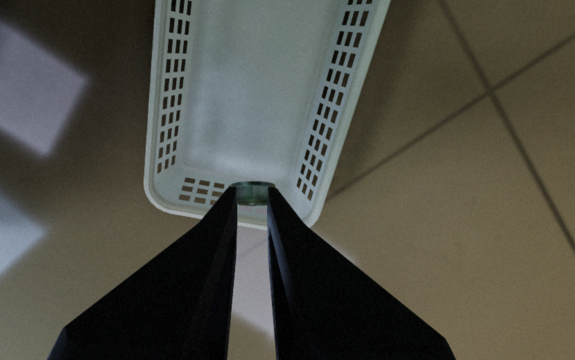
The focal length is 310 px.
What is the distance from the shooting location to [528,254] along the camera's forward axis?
13.27 inches

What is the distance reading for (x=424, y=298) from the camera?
13.79 inches

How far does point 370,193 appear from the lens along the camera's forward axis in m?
0.290

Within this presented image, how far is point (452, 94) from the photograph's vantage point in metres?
0.260

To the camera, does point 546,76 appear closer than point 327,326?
No

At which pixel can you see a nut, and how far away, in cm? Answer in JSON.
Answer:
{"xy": [250, 192], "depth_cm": 10.9}

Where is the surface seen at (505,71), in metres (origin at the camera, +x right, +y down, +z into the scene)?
(0.158, -0.082, 0.257)

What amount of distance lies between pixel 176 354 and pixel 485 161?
0.306 m

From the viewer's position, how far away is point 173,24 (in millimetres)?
211

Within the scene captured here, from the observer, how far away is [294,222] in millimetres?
84

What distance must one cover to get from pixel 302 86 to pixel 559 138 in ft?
0.697

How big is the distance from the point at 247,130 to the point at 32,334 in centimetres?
34.8

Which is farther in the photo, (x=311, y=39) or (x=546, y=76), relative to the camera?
(x=546, y=76)

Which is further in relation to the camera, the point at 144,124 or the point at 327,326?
the point at 144,124

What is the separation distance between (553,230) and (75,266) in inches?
18.02

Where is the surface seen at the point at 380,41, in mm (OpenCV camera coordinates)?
(65, -102, 236)

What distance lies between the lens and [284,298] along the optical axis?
0.098 m

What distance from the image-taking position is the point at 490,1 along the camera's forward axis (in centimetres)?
23.4

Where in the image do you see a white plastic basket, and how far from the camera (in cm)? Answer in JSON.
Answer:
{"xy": [247, 72], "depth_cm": 23.1}
